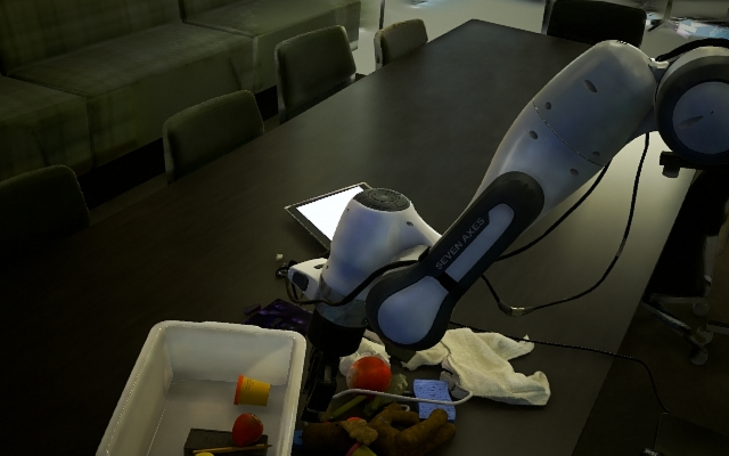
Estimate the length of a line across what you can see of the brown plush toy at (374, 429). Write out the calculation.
Real size ≈ 25.2 cm
Endpoints: (302, 429), (455, 429)
Size in the image = 455 - 302 = 153 px
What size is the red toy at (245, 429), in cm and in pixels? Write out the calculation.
Real size ≈ 4.7 cm
Endpoints: (232, 429), (263, 429)
Size in the image = 263 - 232 = 31 px
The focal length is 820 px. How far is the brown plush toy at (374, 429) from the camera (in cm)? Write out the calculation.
Depth = focal length * real size / size in the image = 820 * 25.2 / 153 = 135.1 cm
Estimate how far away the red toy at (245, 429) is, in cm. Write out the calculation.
Depth = focal length * real size / size in the image = 820 * 4.7 / 31 = 124.3 cm
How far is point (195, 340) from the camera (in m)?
1.436
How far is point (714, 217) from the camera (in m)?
2.425
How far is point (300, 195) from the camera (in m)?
2.167
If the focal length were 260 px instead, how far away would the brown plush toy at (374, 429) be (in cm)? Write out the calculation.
Depth = focal length * real size / size in the image = 260 * 25.2 / 153 = 42.8 cm
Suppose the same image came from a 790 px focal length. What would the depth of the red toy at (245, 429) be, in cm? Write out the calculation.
Depth = focal length * real size / size in the image = 790 * 4.7 / 31 = 119.8 cm
